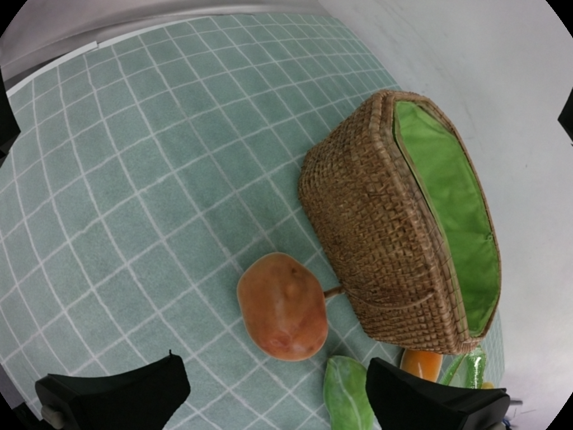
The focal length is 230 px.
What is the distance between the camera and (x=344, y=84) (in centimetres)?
33.1

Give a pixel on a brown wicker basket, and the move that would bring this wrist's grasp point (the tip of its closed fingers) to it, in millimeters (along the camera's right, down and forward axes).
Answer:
(437,258), offset (115, -48, 47)

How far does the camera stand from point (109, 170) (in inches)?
6.52

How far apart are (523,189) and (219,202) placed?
0.592 meters

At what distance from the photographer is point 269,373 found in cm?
18.3

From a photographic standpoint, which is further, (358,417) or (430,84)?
(430,84)

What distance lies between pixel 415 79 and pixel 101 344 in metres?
0.660

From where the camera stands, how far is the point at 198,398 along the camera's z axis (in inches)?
5.90

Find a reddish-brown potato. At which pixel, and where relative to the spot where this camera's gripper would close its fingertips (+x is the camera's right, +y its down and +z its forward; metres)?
(281, 295), offset (0.002, -0.026, 0.052)

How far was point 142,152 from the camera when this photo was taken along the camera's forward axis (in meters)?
0.183

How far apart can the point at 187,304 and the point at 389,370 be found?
0.158m

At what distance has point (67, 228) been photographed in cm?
13.7

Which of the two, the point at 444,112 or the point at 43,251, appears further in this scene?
the point at 444,112

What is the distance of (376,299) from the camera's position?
192 millimetres

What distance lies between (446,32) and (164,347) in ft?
2.128

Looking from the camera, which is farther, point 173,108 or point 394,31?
point 394,31

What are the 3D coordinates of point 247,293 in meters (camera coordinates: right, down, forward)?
(-0.027, 0.054, 0.154)

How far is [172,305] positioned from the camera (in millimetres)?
165

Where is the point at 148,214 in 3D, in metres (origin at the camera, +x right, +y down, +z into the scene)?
(-0.118, -0.001, 0.175)
